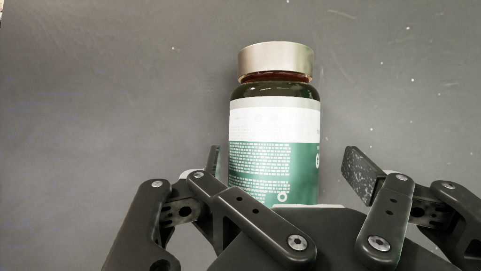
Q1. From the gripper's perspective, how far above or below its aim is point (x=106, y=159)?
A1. Down by 1.9 centimetres.

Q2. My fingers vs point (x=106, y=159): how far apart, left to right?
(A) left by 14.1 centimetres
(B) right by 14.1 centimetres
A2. (A) left by 14.1 centimetres

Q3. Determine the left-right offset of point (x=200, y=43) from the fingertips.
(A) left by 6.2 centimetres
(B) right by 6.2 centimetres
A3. (A) left by 6.2 centimetres

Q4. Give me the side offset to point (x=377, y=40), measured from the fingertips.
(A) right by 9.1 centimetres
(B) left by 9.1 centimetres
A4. (A) right by 9.1 centimetres

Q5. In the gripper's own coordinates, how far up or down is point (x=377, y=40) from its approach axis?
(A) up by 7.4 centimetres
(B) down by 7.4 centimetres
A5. (A) up by 7.4 centimetres

